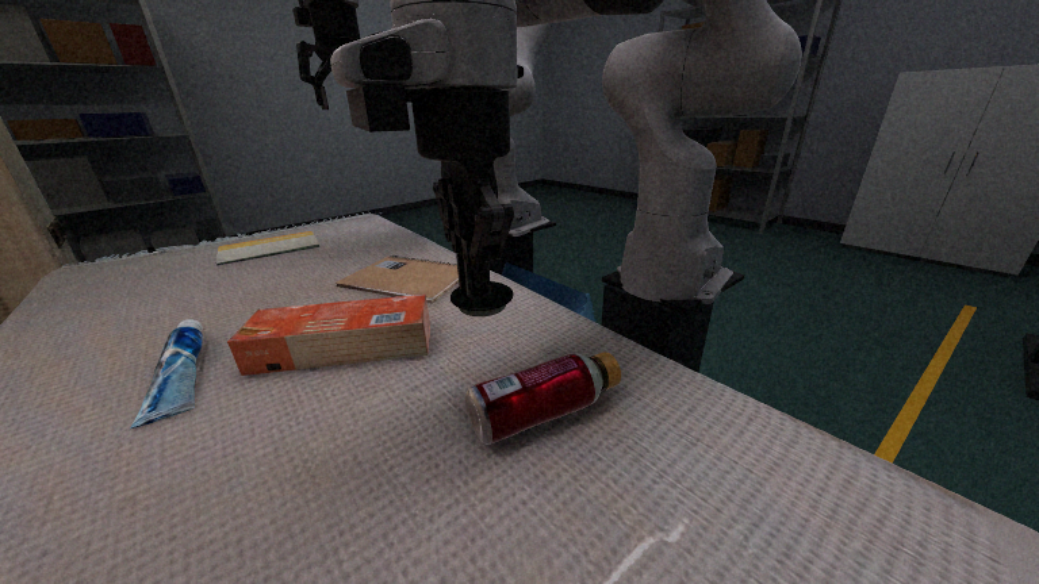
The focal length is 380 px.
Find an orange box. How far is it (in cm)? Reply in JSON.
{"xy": [292, 341], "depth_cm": 47.3}
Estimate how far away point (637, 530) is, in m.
0.297
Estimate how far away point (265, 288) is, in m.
0.727
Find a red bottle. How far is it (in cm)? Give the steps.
Location: (518, 411)
Endpoints: (469, 419), (604, 367)
Size in the image = √((604 - 469)² + (419 - 367)²) = 145 px
Actual size ≈ 15.0 cm
Distance = focal length × actual size / size in the image = 380 × 15.0 / 145 = 39.3 cm
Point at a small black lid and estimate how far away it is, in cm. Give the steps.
Location: (470, 307)
Endpoints: (453, 305), (513, 294)
Size in the image = √((513 - 453)² + (305 - 294)²) = 61 px
Actual size ≈ 5.9 cm
Distance = focal length × actual size / size in the image = 380 × 5.9 / 61 = 36.8 cm
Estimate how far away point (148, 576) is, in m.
0.276
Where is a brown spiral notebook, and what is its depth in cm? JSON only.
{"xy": [413, 272], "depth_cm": 75.9}
